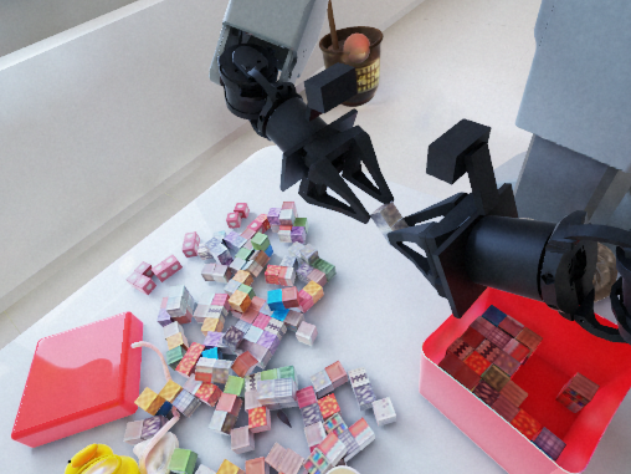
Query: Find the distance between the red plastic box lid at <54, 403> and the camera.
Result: Maybe 17.0 inches.
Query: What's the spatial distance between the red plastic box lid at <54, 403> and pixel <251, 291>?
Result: I get 10.5 inches.
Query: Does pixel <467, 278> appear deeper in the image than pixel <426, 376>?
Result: no
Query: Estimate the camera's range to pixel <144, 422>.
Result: About 16.4 inches from the camera.
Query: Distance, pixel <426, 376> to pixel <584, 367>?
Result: Estimated: 6.8 inches.
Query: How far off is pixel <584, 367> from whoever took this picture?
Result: 14.7 inches or so.
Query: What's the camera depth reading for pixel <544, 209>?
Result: Looks like 23.0 inches.
